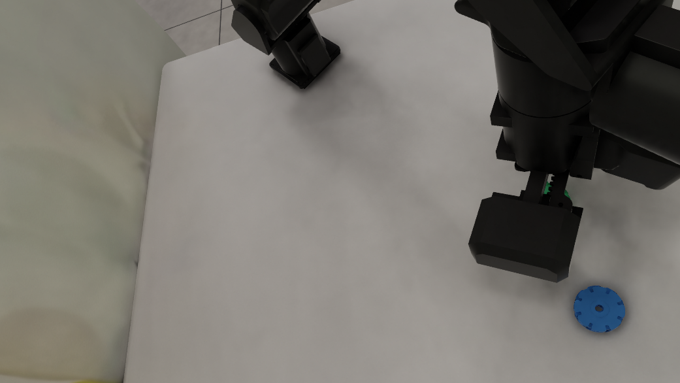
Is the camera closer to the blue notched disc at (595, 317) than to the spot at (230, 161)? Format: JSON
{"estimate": true}

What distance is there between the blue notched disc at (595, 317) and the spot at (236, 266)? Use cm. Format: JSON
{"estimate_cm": 31.9}

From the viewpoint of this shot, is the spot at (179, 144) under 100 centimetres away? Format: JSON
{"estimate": true}

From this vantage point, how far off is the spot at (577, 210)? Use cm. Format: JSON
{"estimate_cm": 35.1}

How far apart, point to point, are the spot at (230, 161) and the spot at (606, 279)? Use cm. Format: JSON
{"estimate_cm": 38.6}

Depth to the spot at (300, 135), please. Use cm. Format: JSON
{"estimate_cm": 56.5}

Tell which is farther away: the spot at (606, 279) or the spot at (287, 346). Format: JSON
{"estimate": "spot at (287, 346)"}

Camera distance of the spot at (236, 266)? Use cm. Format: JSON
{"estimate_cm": 51.5}

